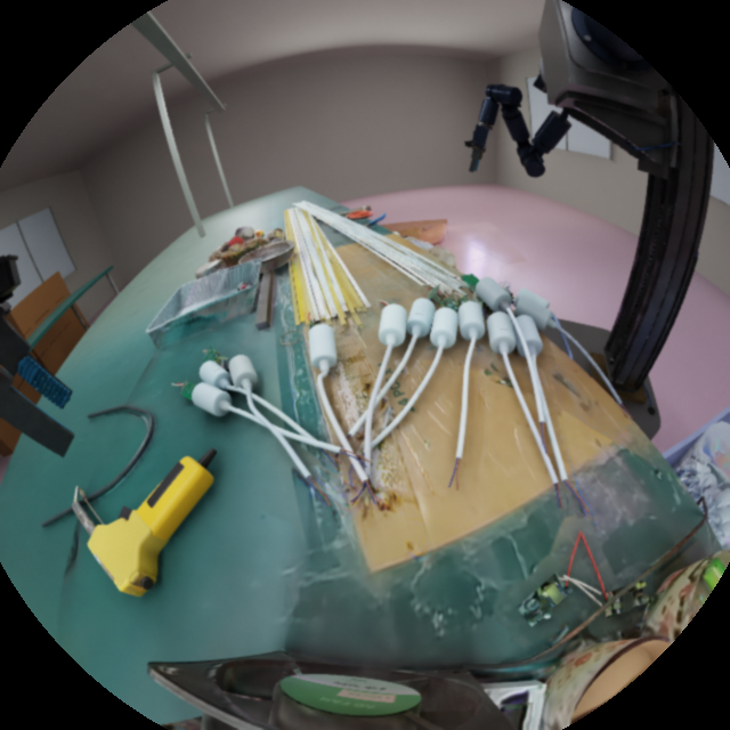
Tell me the depth offset from the circuit board at pixel (542,605) to the white socket at pixel (416,327). Report lengths in inches. Roughly is fine. Answer: 8 inches
Give me the range from the camera to pixel (357,653). Report lengths in inches. Roughly is fine. Answer: 4 inches
The black cord at pixel (135,460) is it farther from camera than pixel (305,533)? (Y/N) Answer: Y
Okay, pixel (521,615) versus pixel (313,549): which one's closer to the camera? Answer: pixel (521,615)
In three-dimensional space, how far apart are the black cord at pixel (135,460) and the white socket at pixel (416,327) (inches)? Roughly is fine. Answer: 14 inches
is pixel (441,584) more distant from the lens than pixel (556,492)
(Y/N) Answer: N
How much distance separates the camera from pixel (302,629) (inches)? Roughly is fine. Answer: 5 inches
